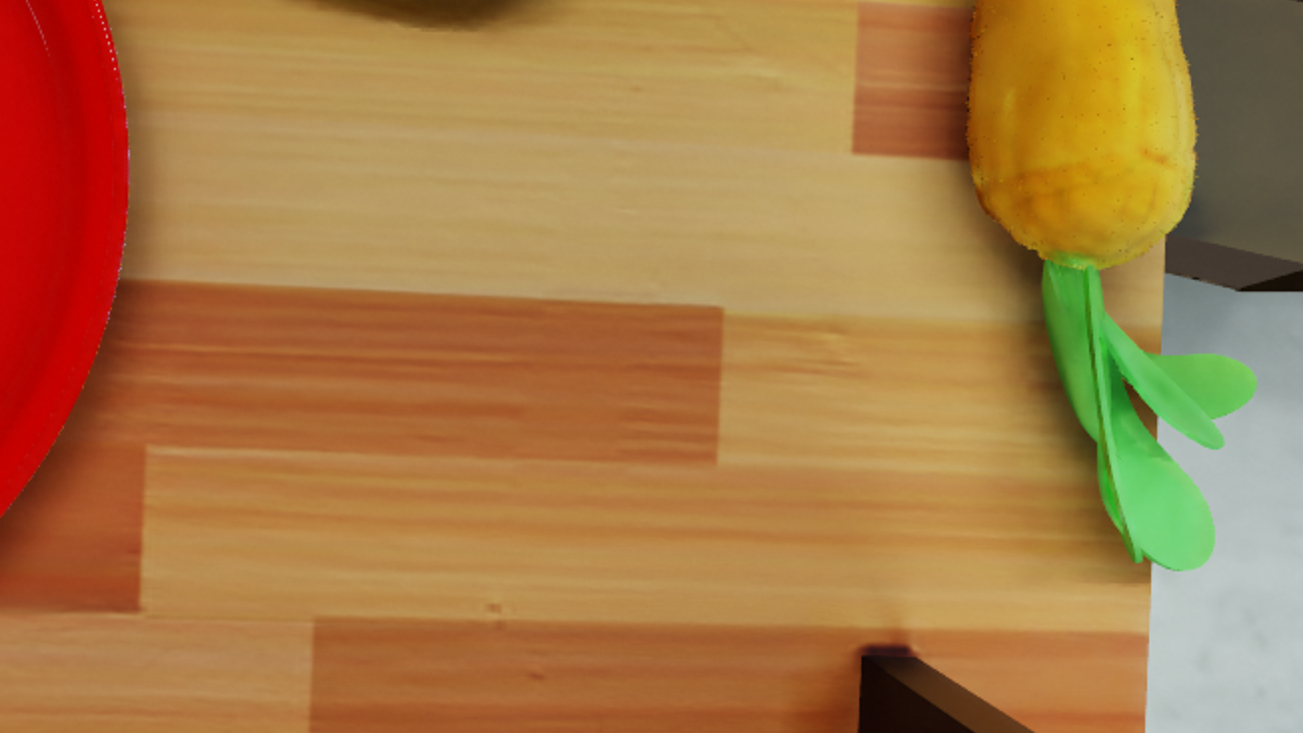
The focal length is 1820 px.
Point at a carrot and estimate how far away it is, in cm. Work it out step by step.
Pixel: (1040, 130)
Edges: (967, 151), (1192, 108)
Apparent size = √((1192 - 967)² + (151 - 108)²) = 229 px
Real size ≈ 3.9 cm
Depth = focal length × real size / apparent size = 1820 × 3.9 / 229 = 31.0 cm
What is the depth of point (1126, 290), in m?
0.355
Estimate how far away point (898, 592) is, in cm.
34.8
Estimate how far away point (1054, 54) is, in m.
0.316
